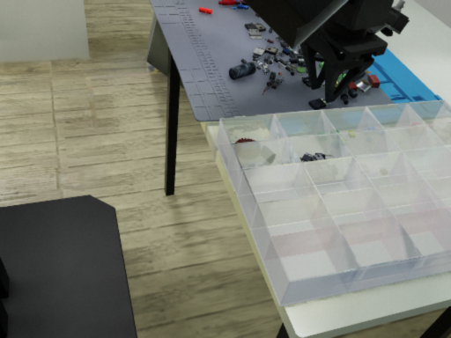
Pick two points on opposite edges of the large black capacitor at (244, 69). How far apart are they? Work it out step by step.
Real span: about 4.3 cm
Edges: (229, 75), (255, 66)
Span in pixels = sqrt((255 - 229)^2 + (75 - 66)^2) = 28 px
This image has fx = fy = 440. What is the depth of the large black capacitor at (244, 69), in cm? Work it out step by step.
Depth = focal length * real span / span in pixels = 440 * 4.3 / 28 = 67.6 cm
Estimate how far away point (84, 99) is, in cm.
194.3
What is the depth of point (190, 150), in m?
1.79
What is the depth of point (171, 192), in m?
1.59
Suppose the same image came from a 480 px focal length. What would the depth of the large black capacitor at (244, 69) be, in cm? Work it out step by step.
Depth = focal length * real span / span in pixels = 480 * 4.3 / 28 = 73.7 cm
